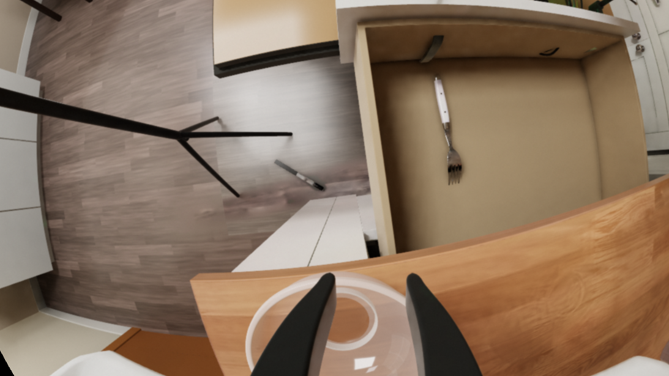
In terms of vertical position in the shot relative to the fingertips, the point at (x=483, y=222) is further up.
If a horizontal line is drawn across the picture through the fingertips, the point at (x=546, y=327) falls below it.
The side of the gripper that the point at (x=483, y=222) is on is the right.
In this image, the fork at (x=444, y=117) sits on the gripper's right.
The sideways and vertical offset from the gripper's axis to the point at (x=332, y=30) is 7.1cm left and 25.4cm up.
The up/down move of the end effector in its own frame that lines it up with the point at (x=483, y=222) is 8.3cm down.
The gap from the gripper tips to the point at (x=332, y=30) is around 41.2cm.
